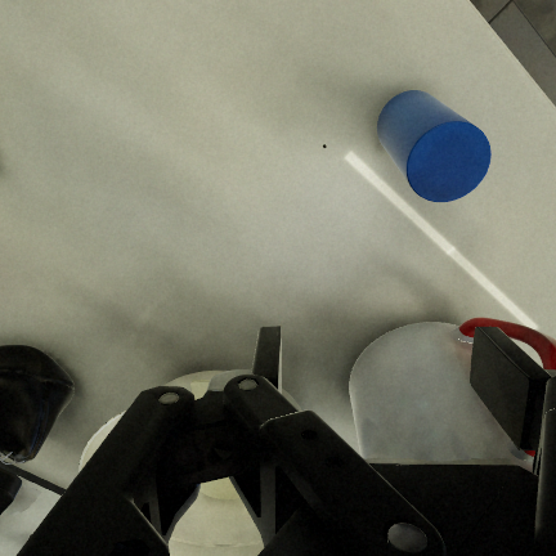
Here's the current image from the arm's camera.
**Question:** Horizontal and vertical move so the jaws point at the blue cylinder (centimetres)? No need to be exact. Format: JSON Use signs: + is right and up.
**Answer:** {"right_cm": 2, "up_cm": 7}

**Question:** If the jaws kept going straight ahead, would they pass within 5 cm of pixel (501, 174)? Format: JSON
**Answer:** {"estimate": false}

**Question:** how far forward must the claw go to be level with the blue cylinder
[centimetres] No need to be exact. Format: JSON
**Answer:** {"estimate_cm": 2}

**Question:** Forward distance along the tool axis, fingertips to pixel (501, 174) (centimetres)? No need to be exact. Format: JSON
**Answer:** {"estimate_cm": 9}

